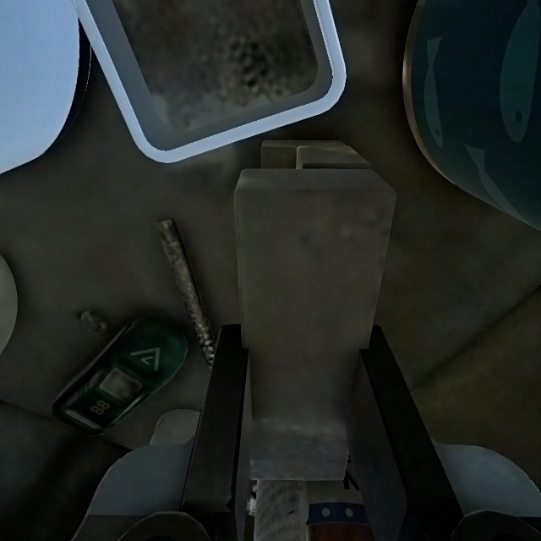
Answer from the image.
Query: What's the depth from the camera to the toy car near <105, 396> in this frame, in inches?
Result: ~5.4 inches
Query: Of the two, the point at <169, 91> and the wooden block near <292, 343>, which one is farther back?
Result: the point at <169, 91>
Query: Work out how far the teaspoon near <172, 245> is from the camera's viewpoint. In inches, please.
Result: ~4.8 inches
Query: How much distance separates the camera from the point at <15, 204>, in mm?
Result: ~118 millimetres
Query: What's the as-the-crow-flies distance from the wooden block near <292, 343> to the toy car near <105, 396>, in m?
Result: ~0.108 metres
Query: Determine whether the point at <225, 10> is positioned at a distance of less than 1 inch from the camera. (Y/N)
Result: N
